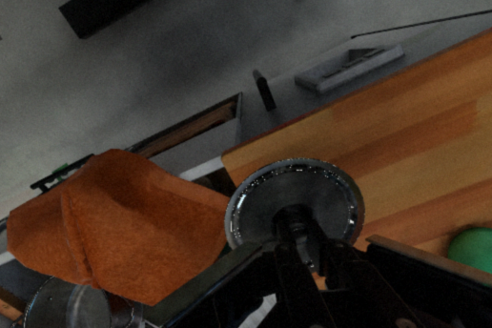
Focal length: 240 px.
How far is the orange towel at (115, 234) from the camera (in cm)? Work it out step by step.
Real size ≈ 14.1 cm
Edges: (98, 288), (141, 156)
Apparent size = √((141 − 98)² + (288 − 156)²) = 139 px
Depth = focal length × real size ÷ apparent size = 240 × 14.1 ÷ 139 = 24.3 cm
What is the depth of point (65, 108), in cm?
71.3
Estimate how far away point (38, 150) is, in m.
0.769
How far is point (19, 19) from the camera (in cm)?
60.5
